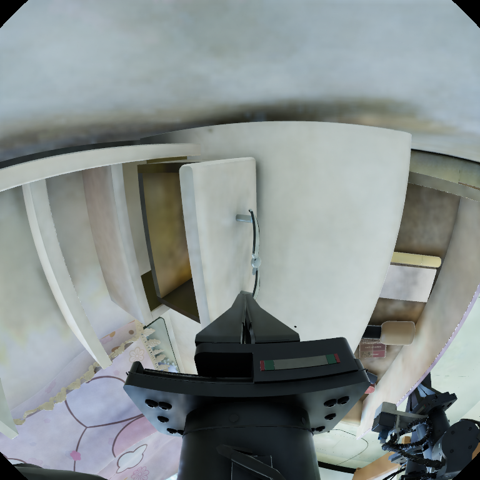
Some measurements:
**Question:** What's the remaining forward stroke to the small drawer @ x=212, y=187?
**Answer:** 0.029 meters

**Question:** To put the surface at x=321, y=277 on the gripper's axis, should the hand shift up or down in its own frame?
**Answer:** down

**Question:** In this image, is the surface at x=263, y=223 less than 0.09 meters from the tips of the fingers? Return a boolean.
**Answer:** false

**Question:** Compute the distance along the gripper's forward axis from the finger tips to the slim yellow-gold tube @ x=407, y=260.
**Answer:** 0.109 meters

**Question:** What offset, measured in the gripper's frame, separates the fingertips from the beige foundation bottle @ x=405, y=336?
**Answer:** 0.294 meters to the right, 0.163 meters down, 0.064 meters forward

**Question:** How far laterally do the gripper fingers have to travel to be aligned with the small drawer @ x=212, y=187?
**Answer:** 0.025 meters to the left

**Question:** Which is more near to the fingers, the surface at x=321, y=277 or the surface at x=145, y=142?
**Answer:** the surface at x=321, y=277

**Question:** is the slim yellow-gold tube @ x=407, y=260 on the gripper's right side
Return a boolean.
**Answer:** true

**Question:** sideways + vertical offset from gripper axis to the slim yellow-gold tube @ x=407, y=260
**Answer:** 0.263 meters to the right, 0.029 meters down

